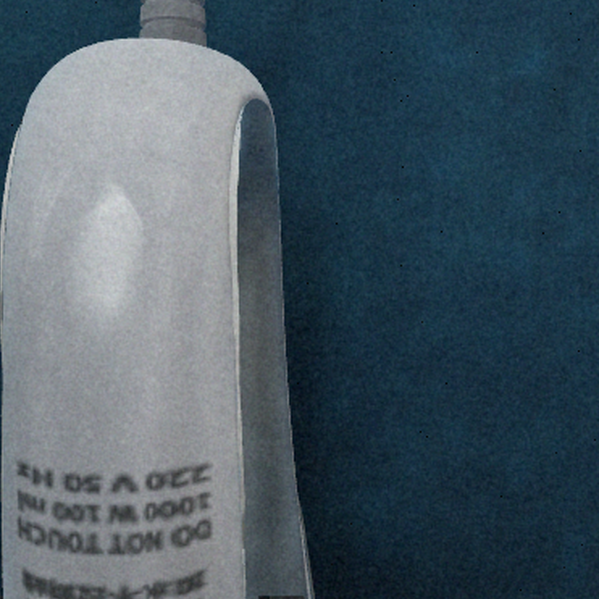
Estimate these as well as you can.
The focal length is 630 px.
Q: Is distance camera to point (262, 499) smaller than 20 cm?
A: Yes.
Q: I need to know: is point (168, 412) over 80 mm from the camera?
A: No.
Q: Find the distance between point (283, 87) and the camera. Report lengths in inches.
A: 7.3 in.
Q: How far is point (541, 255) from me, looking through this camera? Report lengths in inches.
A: 7.6 in.
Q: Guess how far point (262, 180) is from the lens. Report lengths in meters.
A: 0.109 m.
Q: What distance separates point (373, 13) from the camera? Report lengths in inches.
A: 7.3 in.
